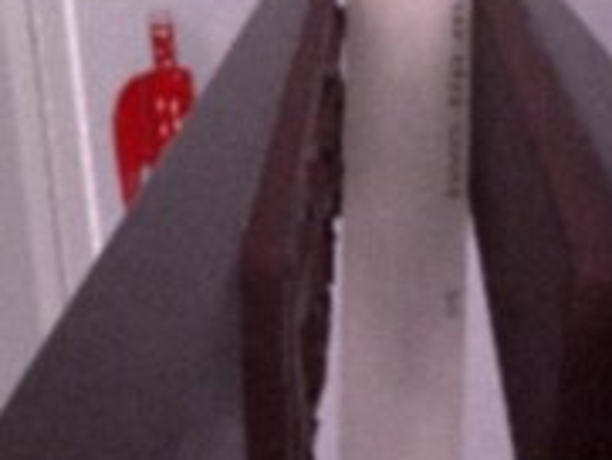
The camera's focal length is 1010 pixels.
Operator: Tell me the distance from the viewpoint to the surface at (x=515, y=275). Tell me briefly.
Robot: I'd say 6.1 cm.
Operator: Tell me the distance from the viewpoint to the surface at (x=519, y=235). Tell me briefly.
Robot: I'd say 5.9 cm.
Operator: Tell me the distance from the viewpoint to the white cylindrical stick at (x=420, y=356). Tell me briefly.
Robot: I'd say 9.2 cm.
Operator: Tell me the distance from the viewpoint to the surface at (x=414, y=299). Tell me briefly.
Robot: I'd say 9.1 cm.
Operator: Tell me the distance from the viewpoint to the surface at (x=363, y=265). Tell me briefly.
Robot: I'd say 9.2 cm.
